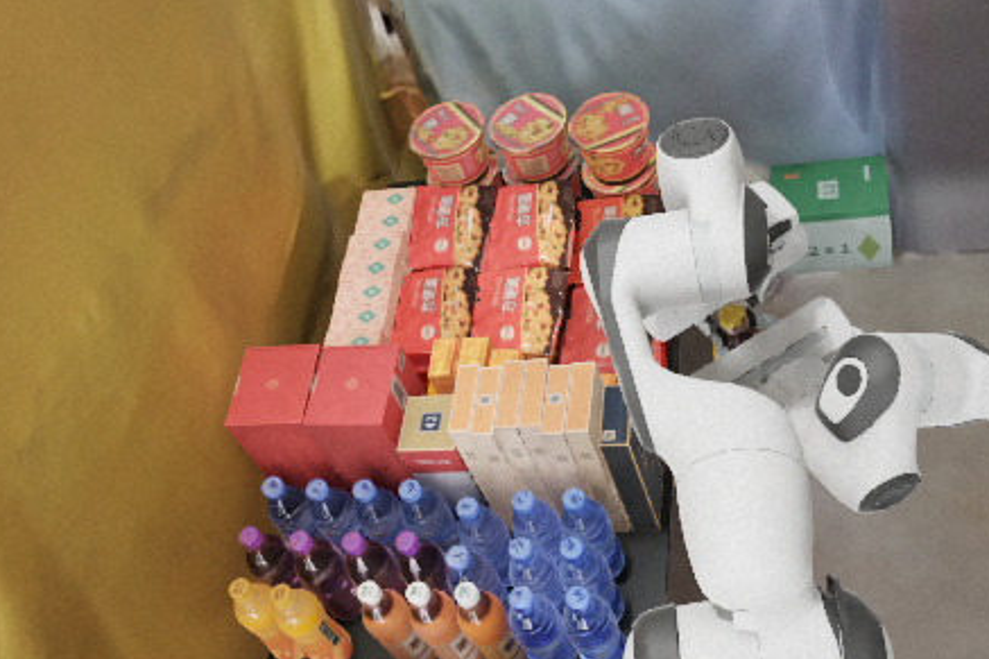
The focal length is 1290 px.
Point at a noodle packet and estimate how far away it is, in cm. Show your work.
Pixel: (537, 211)
Endpoints: (491, 227), (574, 222)
Size in pixels = √((574 − 491)² + (227 − 222)²) = 83 px
Real size ≈ 14.1 cm
Distance from the camera = focal length × real size / size in pixels = 1290 × 14.1 / 83 = 219.1 cm
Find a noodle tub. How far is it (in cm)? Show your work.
Pixel: (623, 127)
Endpoints: (608, 92), (608, 185)
Size in pixels = 185 − 92 = 93 px
Real size ≈ 15.6 cm
Distance from the camera = focal length × real size / size in pixels = 1290 × 15.6 / 93 = 216.4 cm
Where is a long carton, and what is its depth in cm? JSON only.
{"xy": [508, 422], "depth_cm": 173.3}
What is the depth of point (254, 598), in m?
1.803
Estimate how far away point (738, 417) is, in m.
1.067
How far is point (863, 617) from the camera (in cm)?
103.3
